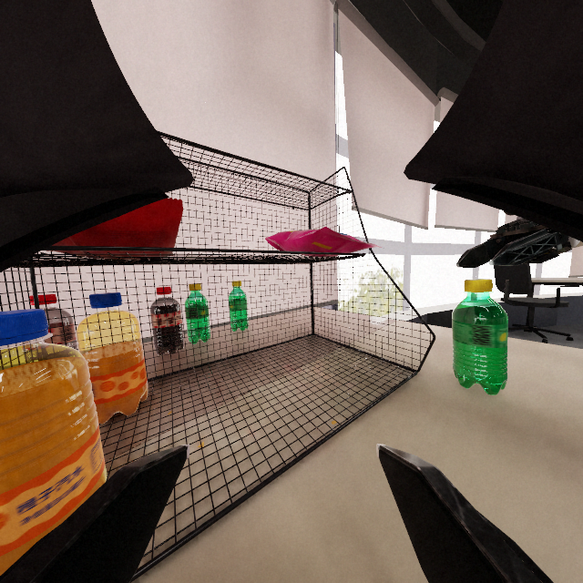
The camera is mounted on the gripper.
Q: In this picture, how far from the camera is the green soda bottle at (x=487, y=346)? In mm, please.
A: 254 mm
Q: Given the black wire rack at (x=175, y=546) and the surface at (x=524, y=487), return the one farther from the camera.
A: The surface at (x=524, y=487)
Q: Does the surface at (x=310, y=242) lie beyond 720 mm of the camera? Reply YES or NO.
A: NO
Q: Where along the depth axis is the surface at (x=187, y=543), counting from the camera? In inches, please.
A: 5 in
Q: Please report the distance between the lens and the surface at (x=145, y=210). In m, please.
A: 0.16 m
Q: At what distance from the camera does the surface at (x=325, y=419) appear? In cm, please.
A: 23 cm
